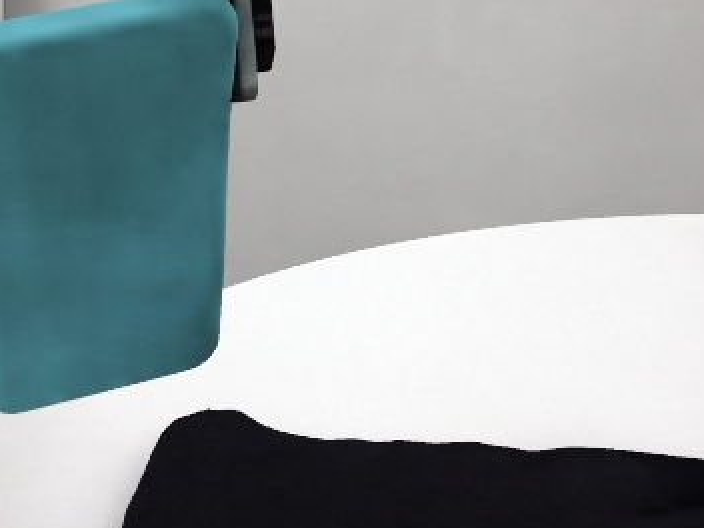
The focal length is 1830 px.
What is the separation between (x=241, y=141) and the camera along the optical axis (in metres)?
1.233

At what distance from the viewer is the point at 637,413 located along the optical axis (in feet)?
2.431

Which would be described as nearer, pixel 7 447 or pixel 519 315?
pixel 7 447

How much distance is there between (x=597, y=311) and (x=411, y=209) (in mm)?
418

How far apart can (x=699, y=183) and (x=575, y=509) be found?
24.73 inches

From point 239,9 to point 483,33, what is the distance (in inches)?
30.21

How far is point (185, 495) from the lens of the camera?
638mm

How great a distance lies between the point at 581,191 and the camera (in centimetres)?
124.4

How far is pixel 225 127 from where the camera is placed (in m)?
0.466

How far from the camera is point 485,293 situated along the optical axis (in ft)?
2.799

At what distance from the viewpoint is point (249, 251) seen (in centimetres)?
126.1

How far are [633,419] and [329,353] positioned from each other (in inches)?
5.18

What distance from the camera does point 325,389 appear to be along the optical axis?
2.433ft

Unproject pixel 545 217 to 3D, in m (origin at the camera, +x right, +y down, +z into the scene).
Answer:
(0.132, -0.032, 1.251)

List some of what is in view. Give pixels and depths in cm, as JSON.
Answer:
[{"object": "teal phone", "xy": [117, 201], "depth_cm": 47.0}]

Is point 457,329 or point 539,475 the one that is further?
point 457,329

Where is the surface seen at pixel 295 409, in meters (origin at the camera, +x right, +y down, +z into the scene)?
(-0.023, 0.057, 0.722)

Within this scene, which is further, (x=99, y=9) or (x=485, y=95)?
(x=485, y=95)
